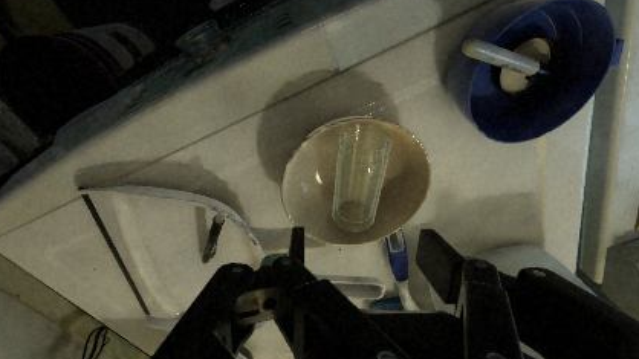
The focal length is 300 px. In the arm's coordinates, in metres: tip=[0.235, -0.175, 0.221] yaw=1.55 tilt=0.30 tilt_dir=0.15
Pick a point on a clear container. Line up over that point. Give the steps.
Clear container: pixel (355, 191)
Where the gripper would land: (328, 134)
Error right in the image ≈ 0.021 m
Error up in the image ≈ -0.034 m
Image right, in the arm's axes = (cos(yaw), sin(yaw)) = (cos(1.55), sin(1.55)) = (0.021, 1.000)
Image up, in the arm's axes = (-sin(yaw), cos(yaw)) = (-1.000, 0.021)
Move = error right * image right + error up * image up = 0.021 * (0.021, 1.000) + (-0.034) * (-1.000, 0.021) = (0.034, 0.020) m
New position = tip + move = (0.235, -0.175) + (0.034, 0.020) = (0.269, -0.155) m
Distance to move = sqrt(0.034^2 + 0.020^2) = 0.039 m
Lined up already (within 0.02 m)? 0.039 >= 0.02, so no
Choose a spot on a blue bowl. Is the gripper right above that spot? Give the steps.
Blue bowl: pixel (584, 57)
Where the gripper would land: (328, 134)
Error right in the image ≈ 0.204 m
Error up in the image ≈ 0.073 m
Image right, in the arm's axes = (cos(yaw), sin(yaw)) = (cos(1.55), sin(1.55)) = (0.021, 1.000)
Image up, in the arm's axes = (-sin(yaw), cos(yaw)) = (-1.000, 0.021)
Move = error right * image right + error up * image up = 0.204 * (0.021, 1.000) + 0.073 * (-1.000, 0.021) = (-0.069, 0.206) m
New position = tip + move = (0.235, -0.175) + (-0.069, 0.206) = (0.166, 0.031) m
Distance to move = sqrt((-0.069)^2 + 0.206^2) = 0.217 m
Lined up (within 0.02 m)? 0.217 >= 0.02, so no
